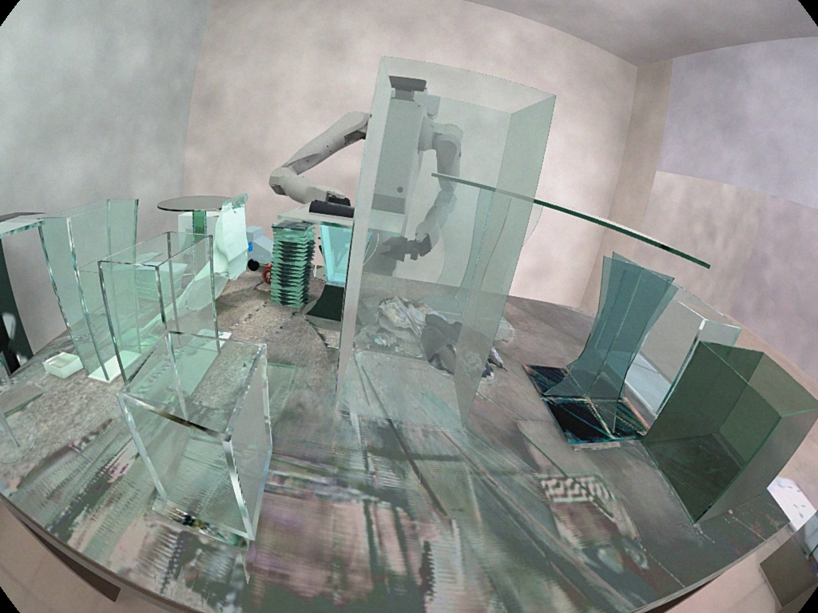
Edge to edge, how wide is the tall clear glass case at (408, 357)? (in centimetres) Round it. Write numbers in words.
twenty-five centimetres

Please tell me the depth of the teal flared glass stand at (585, 387) as seen from the camera. (in centimetres) Round it. Write numbers in words.
seventy-five centimetres

In three-dimensional space, how far apart are the green tank at (739, 416) and the tall clear glass case at (408, 357)? (in centimetres) Round it. Write numbers in words.
sixty-two centimetres

